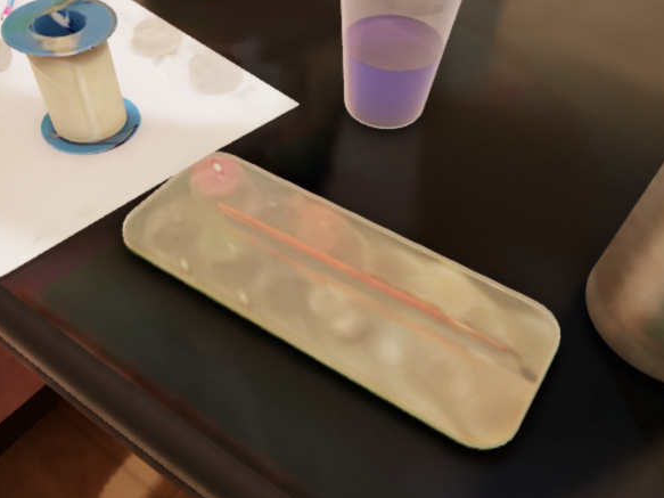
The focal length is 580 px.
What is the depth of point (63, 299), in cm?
26.1
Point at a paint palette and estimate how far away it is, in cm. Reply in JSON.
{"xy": [474, 396], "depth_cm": 22.7}
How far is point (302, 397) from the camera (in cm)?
23.6
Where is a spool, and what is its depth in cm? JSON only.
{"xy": [68, 86], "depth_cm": 28.7}
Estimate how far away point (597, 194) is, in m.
0.308
